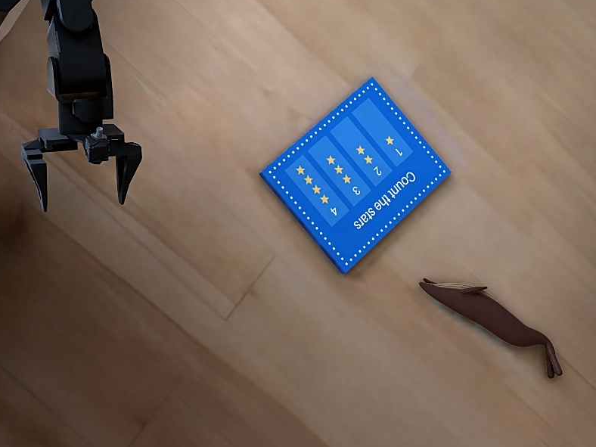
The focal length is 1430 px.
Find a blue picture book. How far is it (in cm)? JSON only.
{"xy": [321, 177], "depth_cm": 242.6}
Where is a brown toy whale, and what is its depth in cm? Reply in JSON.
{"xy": [479, 306], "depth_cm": 244.6}
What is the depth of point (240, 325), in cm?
229.9
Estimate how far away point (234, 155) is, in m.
2.387
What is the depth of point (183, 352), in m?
2.246
